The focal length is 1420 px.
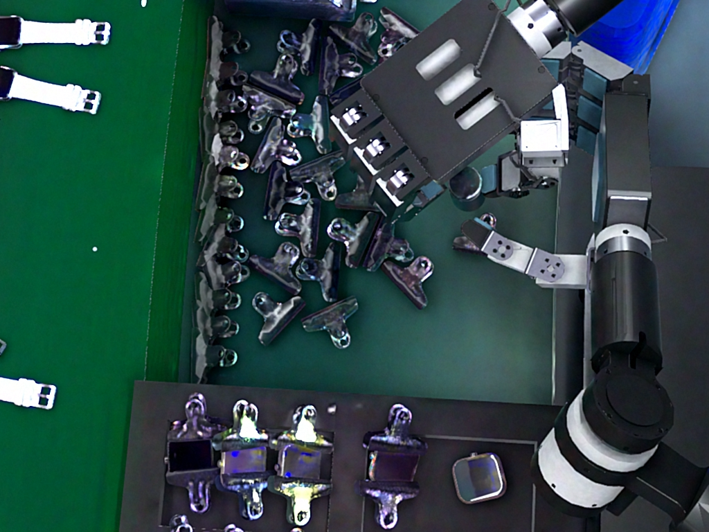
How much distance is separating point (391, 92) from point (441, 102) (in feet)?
0.131

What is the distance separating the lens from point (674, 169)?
170.7cm

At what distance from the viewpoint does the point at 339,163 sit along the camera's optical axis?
1347 mm

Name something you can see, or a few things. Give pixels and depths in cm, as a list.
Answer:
- white watch (28,87): 137.5 cm
- silver clip (269,82): 135.5 cm
- clamped watch case (291,478): 123.1 cm

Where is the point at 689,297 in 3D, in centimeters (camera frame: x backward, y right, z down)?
(-166.9, 39.5, 3.7)

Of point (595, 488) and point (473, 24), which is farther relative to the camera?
point (473, 24)

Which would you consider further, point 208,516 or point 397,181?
point 208,516

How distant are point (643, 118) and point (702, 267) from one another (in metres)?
0.600

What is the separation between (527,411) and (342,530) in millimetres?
195

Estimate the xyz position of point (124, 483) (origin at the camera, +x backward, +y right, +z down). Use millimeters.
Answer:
(-1254, -204, 193)

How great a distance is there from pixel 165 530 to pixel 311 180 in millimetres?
352

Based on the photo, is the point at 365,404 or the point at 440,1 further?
the point at 440,1

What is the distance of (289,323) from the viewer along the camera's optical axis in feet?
4.307

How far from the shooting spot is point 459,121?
1101 mm

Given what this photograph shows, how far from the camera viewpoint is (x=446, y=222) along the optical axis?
1.331 m

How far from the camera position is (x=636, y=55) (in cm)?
207.7

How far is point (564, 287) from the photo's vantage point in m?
1.189

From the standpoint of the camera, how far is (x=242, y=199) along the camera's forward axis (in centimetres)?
134.3
